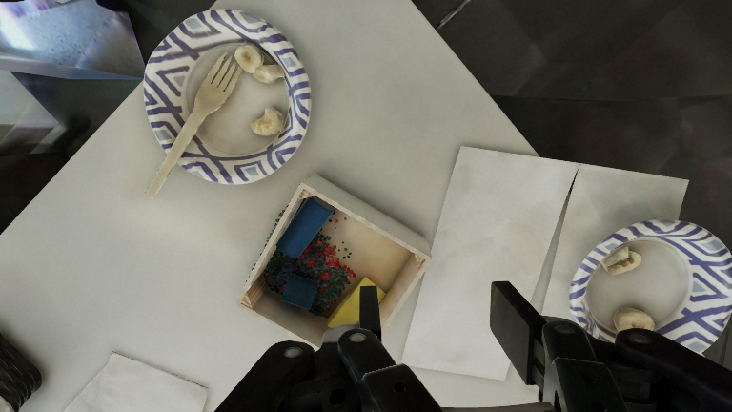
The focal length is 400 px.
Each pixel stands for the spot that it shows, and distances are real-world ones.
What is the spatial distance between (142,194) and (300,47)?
0.724 feet

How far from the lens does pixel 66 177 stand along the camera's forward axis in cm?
41.2

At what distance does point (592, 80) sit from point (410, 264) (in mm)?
951

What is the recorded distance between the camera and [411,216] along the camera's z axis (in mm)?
404

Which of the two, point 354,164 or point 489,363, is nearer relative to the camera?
point 354,164

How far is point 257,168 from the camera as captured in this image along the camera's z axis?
367mm

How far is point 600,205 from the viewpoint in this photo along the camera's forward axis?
0.39m

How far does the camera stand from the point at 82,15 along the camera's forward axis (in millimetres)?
885

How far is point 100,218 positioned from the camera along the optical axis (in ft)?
1.38

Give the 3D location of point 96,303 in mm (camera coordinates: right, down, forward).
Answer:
(-296, 108, 439)

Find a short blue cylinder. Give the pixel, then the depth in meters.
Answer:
(294,291), 0.390 meters

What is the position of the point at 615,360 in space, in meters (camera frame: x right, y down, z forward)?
(0.071, 0.044, 0.113)

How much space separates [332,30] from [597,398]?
1.188 ft

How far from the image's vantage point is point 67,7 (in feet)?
2.77

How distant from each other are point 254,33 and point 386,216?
204 mm

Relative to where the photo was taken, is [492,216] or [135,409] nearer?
[492,216]

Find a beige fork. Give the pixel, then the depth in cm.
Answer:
(210, 99), 37.4 cm

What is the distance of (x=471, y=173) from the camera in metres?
0.39

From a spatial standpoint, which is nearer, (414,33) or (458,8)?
(414,33)
